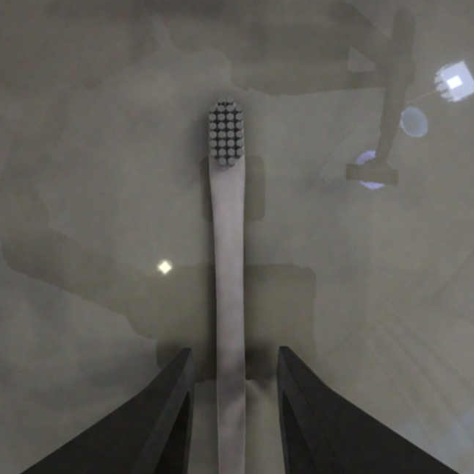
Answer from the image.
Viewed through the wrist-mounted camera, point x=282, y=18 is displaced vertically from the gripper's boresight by 111 mm up.
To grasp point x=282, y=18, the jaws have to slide right.
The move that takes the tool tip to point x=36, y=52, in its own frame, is 73 mm to the left, 106 mm up and 35 mm forward.
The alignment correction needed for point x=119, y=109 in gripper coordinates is 39 mm to the left and 80 mm up.
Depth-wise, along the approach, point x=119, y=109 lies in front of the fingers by 27 mm.
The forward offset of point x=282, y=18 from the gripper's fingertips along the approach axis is 35 mm.
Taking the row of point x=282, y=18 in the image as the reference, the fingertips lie below it.
